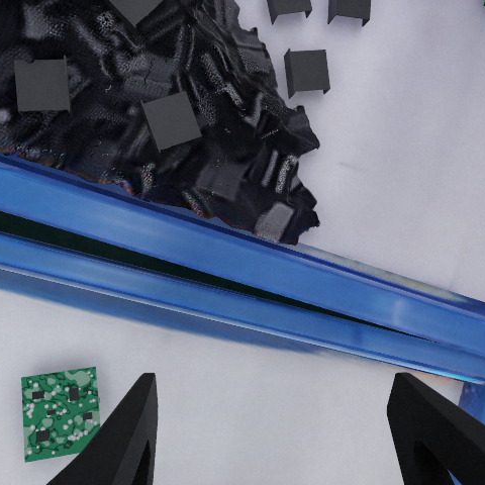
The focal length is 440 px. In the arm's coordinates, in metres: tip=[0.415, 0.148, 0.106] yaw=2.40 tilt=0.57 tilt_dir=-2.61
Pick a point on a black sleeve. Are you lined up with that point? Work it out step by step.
Black sleeve: pixel (309, 77)
Where the gripper would land: (201, 325)
Gap right in the image ≈ 0.055 m
Gap up in the image ≈ 0.128 m
Image right, in the arm's axes = (cos(yaw), sin(yaw)) = (cos(2.40), sin(2.40)) = (-0.737, 0.675)
Image up, in the arm's axes = (-sin(yaw), cos(yaw)) = (-0.675, -0.737)
Move = gap right × image right + gap up × image up = 0.055 × (-0.737, 0.675) + 0.128 × (-0.675, -0.737) = (-0.127, -0.057) m
Target = tip + move = (0.415, 0.148) + (-0.127, -0.057) = (0.288, 0.091) m
Distance to move = √((-0.127)² + (-0.057)²) = 0.139 m
Lined up (within 0.02 m)? 0.139 ≥ 0.02, so no
